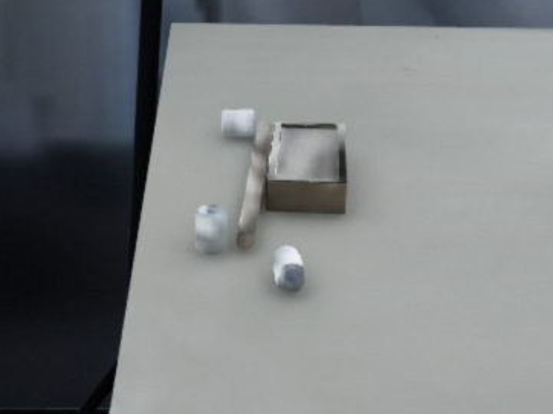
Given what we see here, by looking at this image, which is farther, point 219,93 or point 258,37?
point 258,37

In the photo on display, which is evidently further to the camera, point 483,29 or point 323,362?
point 483,29

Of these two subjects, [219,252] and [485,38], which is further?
[485,38]

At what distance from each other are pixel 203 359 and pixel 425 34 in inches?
25.26

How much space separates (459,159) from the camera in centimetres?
74.6

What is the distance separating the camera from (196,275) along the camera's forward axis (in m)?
0.575

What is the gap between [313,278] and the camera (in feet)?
1.886

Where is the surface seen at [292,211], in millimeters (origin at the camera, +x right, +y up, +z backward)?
(9, -3, -652)

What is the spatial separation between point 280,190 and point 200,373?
0.183 meters

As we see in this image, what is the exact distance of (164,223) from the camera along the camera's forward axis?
2.082 ft

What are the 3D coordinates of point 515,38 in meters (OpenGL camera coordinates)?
(0.225, 0.158, -1.063)

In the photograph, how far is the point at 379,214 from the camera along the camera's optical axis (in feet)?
2.149

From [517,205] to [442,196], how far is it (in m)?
0.044

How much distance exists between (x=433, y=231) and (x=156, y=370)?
0.209 meters

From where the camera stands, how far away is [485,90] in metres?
0.898

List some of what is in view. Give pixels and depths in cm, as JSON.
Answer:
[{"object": "small cylinder", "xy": [291, 258], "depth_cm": 55.4}, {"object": "rolling pin", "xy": [243, 239], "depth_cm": 60.1}, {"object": "box", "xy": [321, 174], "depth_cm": 66.2}]

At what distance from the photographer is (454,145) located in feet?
2.531

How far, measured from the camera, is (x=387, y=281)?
574 millimetres
